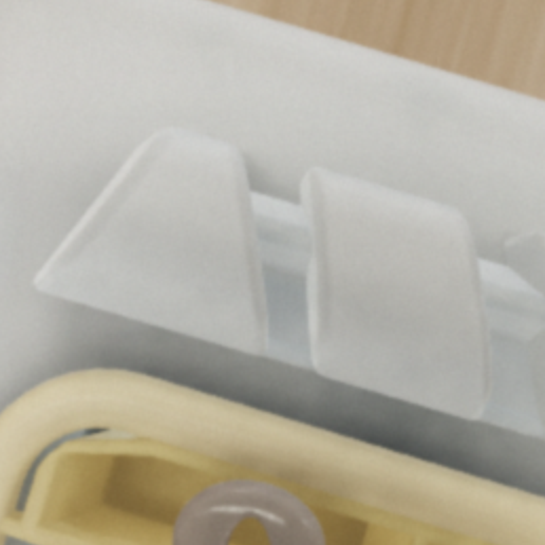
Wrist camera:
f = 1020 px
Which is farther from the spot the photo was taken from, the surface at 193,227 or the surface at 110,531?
The surface at 110,531

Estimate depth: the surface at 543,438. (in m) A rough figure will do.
0.15 m

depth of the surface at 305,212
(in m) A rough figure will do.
0.15 m

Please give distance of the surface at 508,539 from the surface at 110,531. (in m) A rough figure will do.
0.06 m

